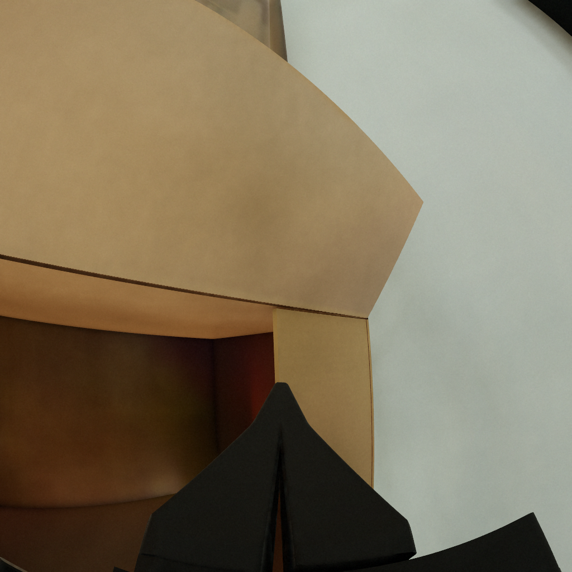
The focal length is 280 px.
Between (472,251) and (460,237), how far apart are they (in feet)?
0.109

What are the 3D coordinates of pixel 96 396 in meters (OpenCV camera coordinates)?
(-0.296, 0.173, 0.351)

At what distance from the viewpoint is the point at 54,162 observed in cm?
8.9

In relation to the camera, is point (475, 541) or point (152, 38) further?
point (152, 38)

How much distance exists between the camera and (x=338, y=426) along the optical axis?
0.245 meters

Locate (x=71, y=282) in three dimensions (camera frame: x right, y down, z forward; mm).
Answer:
(-124, -2, 132)

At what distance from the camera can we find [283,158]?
164 millimetres

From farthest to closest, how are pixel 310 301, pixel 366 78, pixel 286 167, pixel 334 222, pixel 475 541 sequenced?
pixel 366 78 > pixel 310 301 > pixel 334 222 > pixel 286 167 > pixel 475 541

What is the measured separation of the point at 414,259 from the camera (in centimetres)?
48.0

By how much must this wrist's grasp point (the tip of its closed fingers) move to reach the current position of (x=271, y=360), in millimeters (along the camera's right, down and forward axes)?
(-20, 70, 312)

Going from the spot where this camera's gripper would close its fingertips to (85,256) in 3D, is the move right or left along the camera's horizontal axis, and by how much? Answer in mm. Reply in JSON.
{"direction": "left", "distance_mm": 98}

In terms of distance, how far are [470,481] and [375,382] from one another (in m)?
0.264

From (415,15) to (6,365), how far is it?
1.221 m

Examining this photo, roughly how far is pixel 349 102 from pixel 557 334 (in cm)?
70.8

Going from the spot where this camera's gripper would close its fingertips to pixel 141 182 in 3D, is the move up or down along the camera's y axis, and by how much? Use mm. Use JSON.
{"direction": "up", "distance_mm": 93}

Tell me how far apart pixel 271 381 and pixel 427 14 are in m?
1.014

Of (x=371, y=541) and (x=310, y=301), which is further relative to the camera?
(x=310, y=301)

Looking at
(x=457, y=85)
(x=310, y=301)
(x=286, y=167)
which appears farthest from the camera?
(x=457, y=85)

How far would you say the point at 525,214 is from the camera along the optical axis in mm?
338

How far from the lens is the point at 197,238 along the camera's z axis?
0.154 metres

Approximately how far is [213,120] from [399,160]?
1.684 feet

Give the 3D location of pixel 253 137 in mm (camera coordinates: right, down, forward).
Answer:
(-18, -84, 146)

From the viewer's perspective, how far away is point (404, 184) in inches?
9.97

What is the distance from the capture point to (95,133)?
0.095 metres

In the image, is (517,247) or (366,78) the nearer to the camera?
(517,247)

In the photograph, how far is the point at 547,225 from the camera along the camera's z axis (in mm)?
310

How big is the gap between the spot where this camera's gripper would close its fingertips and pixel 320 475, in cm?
6.0
